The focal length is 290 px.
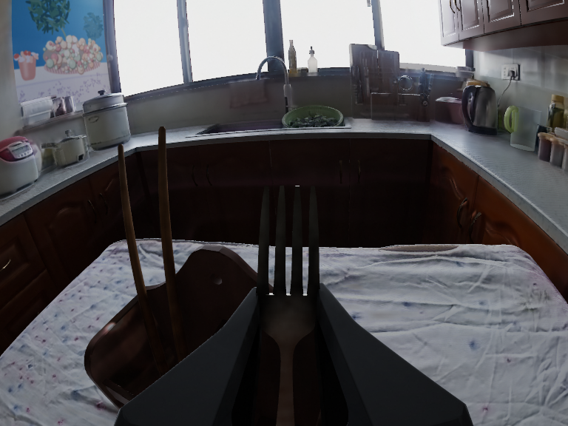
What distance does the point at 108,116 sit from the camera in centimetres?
132.5

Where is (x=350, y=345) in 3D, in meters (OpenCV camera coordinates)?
(0.016, 0.032, 0.063)

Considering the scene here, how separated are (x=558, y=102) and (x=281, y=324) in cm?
127.8

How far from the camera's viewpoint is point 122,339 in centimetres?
15.4

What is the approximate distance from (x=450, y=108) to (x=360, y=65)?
540 mm

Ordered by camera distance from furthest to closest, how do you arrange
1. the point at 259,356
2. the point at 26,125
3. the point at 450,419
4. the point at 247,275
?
the point at 26,125, the point at 247,275, the point at 259,356, the point at 450,419

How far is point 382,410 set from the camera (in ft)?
0.13

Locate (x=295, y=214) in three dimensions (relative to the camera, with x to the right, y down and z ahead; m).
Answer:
(0.004, 0.000, 0.098)

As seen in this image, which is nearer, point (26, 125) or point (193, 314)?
point (193, 314)

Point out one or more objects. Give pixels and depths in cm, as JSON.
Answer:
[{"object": "wooden chopstick", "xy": [173, 303], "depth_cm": 15.1}, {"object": "measuring jug", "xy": [526, 136], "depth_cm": 82.2}, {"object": "kettle", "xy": [487, 123], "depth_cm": 107.5}]

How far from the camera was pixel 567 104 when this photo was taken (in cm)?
66.7

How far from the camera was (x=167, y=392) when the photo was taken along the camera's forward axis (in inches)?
1.87

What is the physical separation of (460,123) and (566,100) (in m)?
0.67

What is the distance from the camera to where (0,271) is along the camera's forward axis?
59.4 cm

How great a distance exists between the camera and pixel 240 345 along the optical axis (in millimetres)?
68

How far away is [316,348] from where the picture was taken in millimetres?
100

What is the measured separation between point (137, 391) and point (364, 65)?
64.80 inches

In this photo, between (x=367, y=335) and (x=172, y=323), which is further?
(x=172, y=323)
